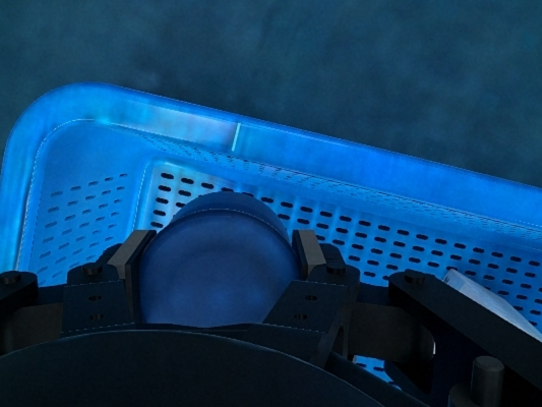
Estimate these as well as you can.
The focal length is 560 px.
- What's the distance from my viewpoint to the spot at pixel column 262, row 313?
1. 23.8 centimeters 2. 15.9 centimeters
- 2.
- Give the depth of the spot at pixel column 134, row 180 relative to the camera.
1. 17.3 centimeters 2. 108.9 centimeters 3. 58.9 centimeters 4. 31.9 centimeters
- 4.
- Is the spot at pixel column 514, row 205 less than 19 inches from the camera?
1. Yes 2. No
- 1.
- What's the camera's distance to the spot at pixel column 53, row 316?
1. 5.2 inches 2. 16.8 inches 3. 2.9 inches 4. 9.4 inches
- 1.
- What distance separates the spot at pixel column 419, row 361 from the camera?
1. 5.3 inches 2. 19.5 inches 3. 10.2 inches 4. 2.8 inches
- 1.
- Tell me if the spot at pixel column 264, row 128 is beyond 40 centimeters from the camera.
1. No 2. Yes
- 1.
